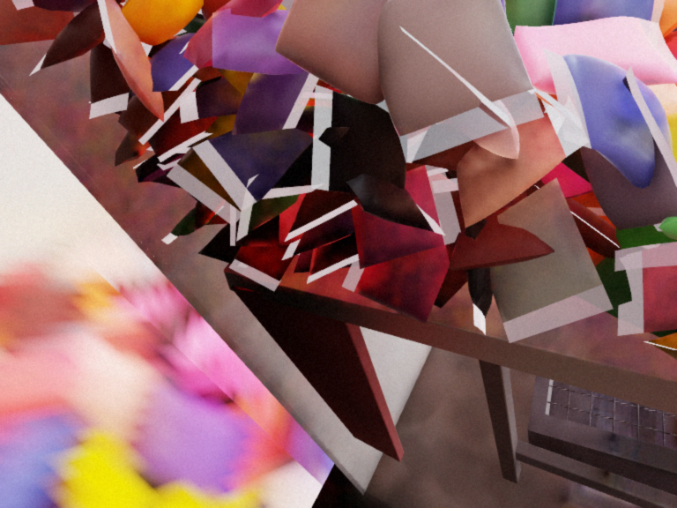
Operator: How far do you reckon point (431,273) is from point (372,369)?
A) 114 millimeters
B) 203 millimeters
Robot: B
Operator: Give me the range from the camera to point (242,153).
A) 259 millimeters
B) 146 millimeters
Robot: A
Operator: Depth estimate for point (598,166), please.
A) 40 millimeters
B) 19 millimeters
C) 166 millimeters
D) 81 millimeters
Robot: C
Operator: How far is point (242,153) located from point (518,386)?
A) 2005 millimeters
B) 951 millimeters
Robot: B
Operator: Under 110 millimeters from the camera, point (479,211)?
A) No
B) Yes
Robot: A
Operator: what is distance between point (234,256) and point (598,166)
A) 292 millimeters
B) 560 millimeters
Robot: A
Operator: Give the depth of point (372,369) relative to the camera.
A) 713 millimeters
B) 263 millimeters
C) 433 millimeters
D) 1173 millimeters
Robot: C
